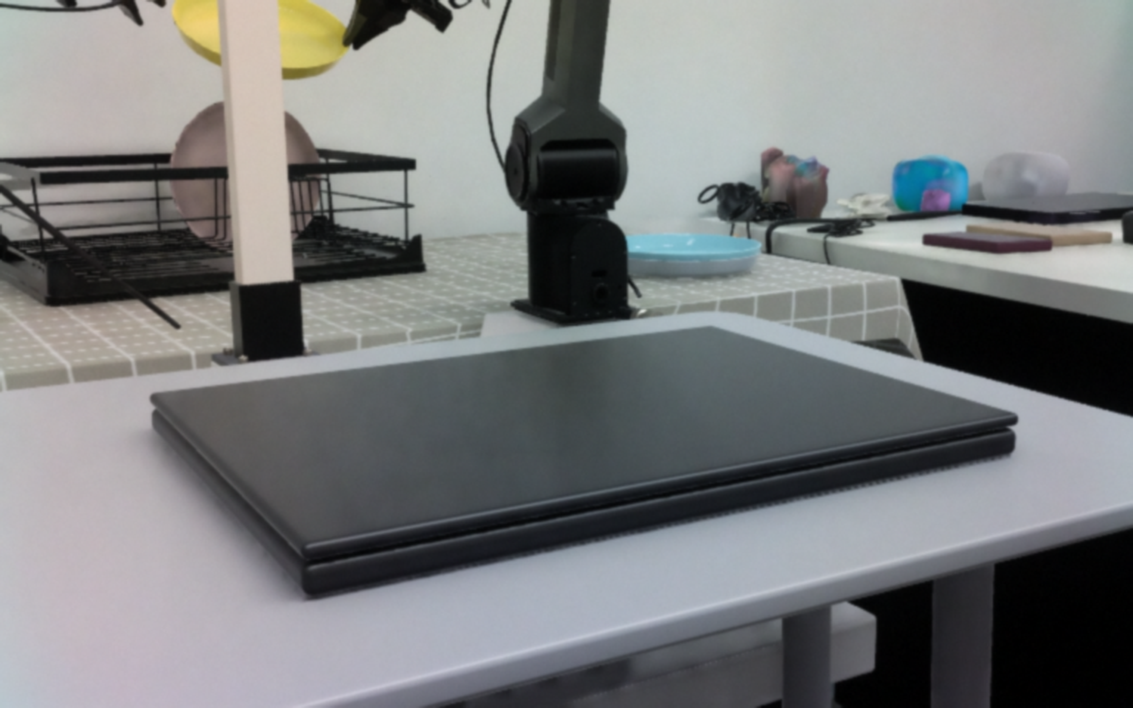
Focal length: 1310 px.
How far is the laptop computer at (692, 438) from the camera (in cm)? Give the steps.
True size ≈ 32.7 cm
Opposite edges: (215, 496), (980, 404)
Apparent size = √((980 - 215)² + (496 - 404)²) = 771 px
Depth = focal length · true size / apparent size = 1310 · 32.7 / 771 = 55.6 cm
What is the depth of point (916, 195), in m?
2.072
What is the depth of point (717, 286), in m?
1.377
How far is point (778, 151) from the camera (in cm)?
199.9
